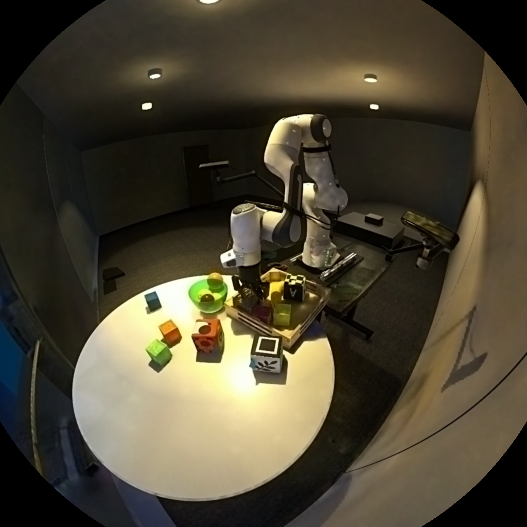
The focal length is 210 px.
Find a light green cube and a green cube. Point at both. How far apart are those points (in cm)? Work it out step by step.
Light green cube: at (279, 313), depth ≈ 68.3 cm
Green cube: at (161, 350), depth ≈ 54.3 cm
Gap across the image ≈ 36.6 cm
Depth gap = 68.3 − 54.3 = 14.0 cm
Distance = √(gap across the image² + depth gap²) = √(36.6² + 14.0²) = 39.2 cm
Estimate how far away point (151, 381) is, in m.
0.496
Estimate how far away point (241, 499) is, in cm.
70.4
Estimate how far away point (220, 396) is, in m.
0.475
